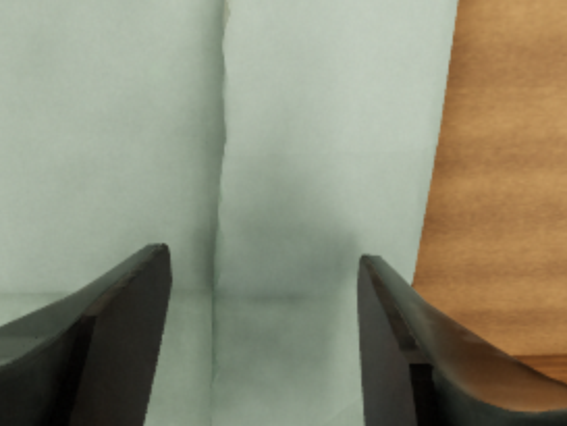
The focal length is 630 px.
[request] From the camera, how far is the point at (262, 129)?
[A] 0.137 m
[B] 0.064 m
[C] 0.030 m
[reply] A
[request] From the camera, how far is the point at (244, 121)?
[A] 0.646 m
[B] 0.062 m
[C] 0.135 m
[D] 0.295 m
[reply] C
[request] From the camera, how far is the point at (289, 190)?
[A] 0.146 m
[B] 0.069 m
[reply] A
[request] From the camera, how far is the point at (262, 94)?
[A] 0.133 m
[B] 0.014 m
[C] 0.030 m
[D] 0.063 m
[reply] A
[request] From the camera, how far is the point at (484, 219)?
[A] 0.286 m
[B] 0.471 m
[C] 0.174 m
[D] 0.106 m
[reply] C
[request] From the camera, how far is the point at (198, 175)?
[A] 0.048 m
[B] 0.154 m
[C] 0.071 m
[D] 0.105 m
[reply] B
